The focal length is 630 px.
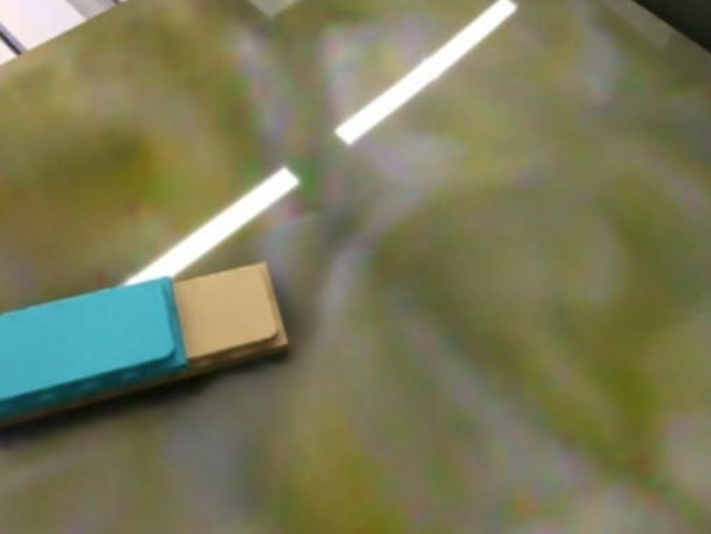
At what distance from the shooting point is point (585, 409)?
0.10m

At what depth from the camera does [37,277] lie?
11.0 cm

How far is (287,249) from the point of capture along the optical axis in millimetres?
115

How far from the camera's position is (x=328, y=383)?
0.343ft

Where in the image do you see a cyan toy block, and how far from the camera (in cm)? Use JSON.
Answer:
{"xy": [10, 358], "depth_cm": 9.4}

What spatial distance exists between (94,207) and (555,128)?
0.308ft

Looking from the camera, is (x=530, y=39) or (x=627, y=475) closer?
(x=627, y=475)

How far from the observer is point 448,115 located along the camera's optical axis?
0.13 meters

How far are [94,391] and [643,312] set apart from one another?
95mm

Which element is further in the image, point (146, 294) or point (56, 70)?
point (56, 70)

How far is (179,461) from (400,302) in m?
0.04

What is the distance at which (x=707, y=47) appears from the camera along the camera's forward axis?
146mm

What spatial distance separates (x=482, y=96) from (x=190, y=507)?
0.322 ft

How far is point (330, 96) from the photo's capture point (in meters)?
0.13

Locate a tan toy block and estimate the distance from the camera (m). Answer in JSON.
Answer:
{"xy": [228, 319], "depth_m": 0.103}

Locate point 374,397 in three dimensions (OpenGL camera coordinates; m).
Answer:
(0.003, -0.022, -0.104)

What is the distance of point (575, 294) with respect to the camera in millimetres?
115

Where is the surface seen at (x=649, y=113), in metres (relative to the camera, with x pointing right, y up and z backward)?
(0.065, 0.034, -0.136)

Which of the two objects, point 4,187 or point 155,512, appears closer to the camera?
point 155,512
